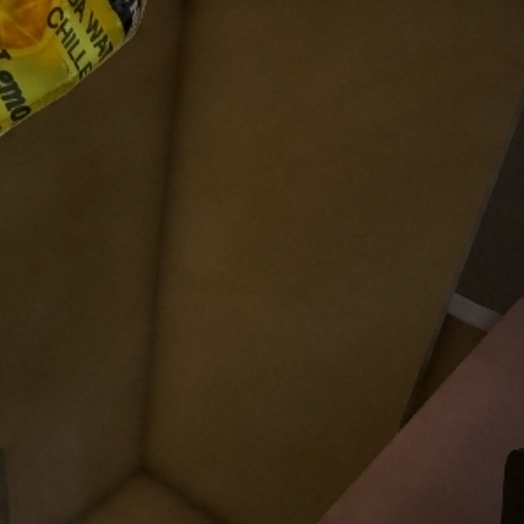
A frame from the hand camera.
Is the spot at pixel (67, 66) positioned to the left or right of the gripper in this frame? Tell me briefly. Going by the photo, left.
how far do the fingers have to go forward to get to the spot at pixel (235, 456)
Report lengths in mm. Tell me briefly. Still 404 mm.
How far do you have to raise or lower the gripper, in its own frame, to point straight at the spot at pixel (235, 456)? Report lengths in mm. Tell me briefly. Go 125 mm down.
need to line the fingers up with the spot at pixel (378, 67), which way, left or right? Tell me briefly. Right, judging by the image.
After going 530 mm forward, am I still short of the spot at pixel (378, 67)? no
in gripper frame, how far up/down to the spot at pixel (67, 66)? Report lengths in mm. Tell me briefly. Shift 75 mm up.
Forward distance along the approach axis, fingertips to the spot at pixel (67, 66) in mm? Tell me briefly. Roughly 155 mm ahead of the tips.
